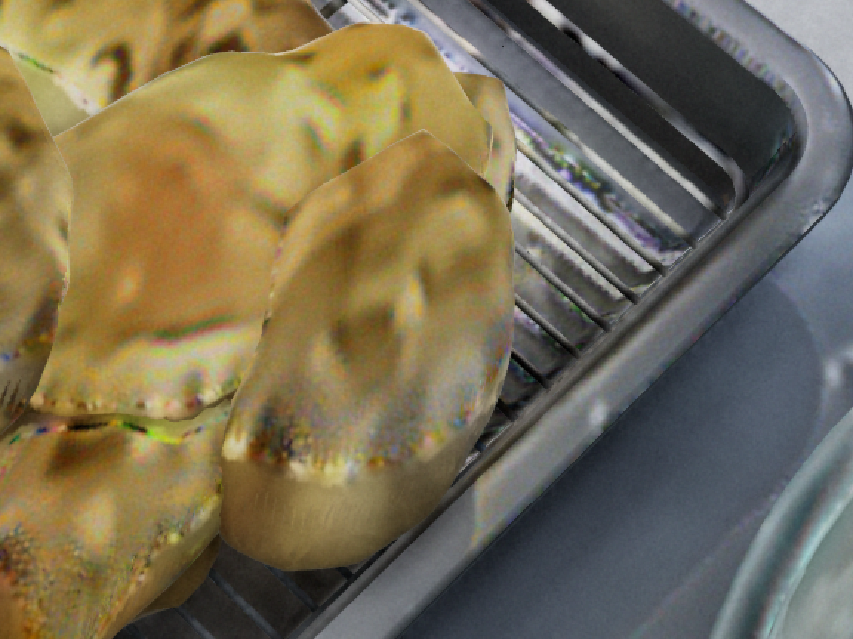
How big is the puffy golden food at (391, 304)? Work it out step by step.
True span ≈ 9.8 cm
Endpoints: (317, 569), (438, 139)
Apparent span = √((438 - 317)² + (569 - 139)²) = 447 px
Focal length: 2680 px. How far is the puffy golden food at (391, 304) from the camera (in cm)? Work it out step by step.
Depth = focal length × true span / apparent span = 2680 × 9.8 / 447 = 58.8 cm
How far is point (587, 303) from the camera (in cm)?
64.5
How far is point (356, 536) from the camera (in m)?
0.579
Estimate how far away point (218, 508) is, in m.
0.579
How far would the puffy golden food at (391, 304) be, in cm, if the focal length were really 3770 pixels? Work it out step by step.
Depth = focal length × true span / apparent span = 3770 × 9.8 / 447 = 82.7 cm
